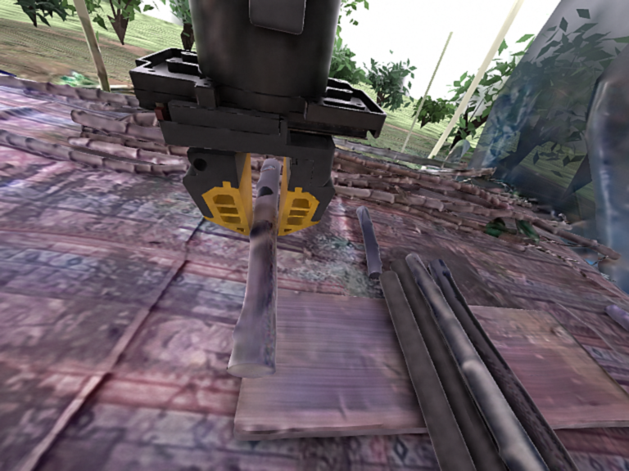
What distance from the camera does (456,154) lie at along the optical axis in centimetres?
114.9

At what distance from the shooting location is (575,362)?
0.859 feet

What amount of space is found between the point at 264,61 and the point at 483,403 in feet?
0.829

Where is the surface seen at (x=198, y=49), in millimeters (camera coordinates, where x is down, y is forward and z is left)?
(-71, 85, 44)

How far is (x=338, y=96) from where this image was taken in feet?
0.370

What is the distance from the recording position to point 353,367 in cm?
19.7

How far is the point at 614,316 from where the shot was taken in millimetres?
391

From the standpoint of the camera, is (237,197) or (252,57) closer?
(252,57)

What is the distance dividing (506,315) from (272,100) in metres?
0.375

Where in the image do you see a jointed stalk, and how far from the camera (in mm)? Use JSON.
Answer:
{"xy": [124, 150], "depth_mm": 420}

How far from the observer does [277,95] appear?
8.6cm

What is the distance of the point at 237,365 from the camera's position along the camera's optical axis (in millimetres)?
98

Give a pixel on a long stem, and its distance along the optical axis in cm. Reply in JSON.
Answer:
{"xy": [32, 87], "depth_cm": 39.1}

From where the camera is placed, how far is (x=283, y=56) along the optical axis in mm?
78

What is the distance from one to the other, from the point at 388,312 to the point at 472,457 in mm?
120

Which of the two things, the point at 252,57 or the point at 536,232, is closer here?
the point at 252,57

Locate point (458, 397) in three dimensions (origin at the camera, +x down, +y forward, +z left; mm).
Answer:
(130, 178, -115)

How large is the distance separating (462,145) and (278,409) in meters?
1.446
